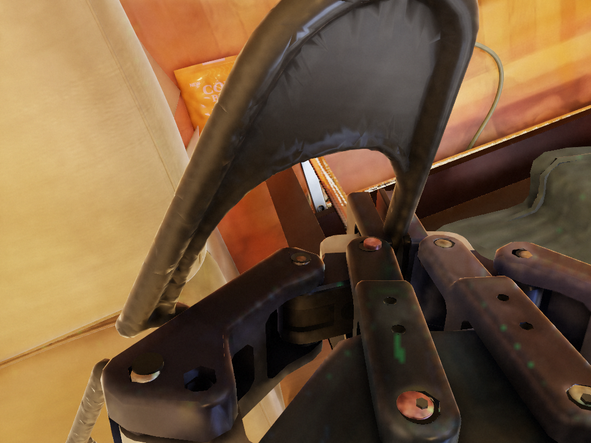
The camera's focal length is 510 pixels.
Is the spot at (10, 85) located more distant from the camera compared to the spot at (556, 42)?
No.

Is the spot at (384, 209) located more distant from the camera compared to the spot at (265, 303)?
Yes.

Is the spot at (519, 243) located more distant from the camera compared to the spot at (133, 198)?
No.

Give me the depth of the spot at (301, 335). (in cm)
12.4 cm.

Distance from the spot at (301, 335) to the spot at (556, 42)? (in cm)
108.4 cm.

